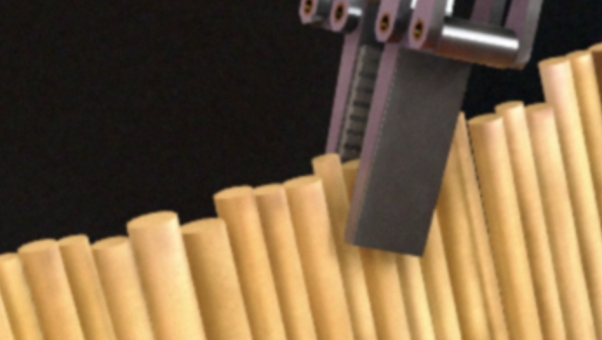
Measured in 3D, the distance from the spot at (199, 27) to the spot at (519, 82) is 0.36m.
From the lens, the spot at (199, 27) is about 1.90m away.
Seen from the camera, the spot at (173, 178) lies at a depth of 1.81m.
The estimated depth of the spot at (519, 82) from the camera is 1.57m.
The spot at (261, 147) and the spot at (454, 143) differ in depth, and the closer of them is the spot at (454, 143).
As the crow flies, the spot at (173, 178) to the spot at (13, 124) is 0.09m.
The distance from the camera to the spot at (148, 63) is 1.87m.
